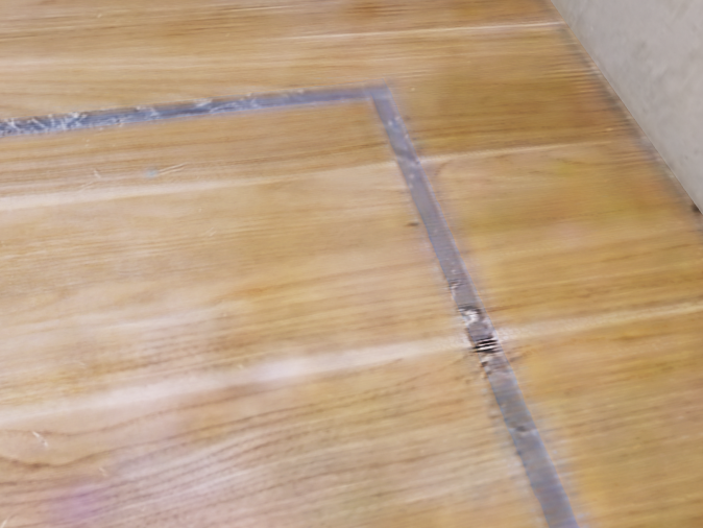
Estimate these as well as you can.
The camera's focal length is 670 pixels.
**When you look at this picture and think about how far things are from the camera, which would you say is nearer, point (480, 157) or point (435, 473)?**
point (435, 473)

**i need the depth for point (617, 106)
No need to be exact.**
26 inches.

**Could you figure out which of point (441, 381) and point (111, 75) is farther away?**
I think point (111, 75).

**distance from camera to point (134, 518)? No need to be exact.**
It's 15 inches away.

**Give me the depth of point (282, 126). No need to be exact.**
I'd say 23 inches.

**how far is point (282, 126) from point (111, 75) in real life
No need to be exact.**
That's roughly 6 inches.

